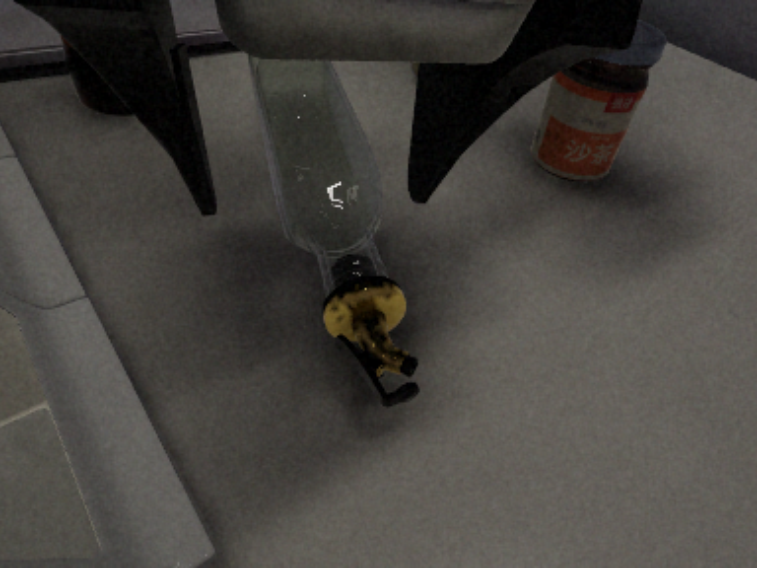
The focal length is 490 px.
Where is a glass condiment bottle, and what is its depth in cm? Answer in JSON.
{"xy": [292, 95], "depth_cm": 28.7}
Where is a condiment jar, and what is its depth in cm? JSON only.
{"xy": [580, 103], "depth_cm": 32.0}
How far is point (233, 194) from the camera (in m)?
0.306
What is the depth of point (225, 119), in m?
0.368
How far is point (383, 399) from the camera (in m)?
0.183
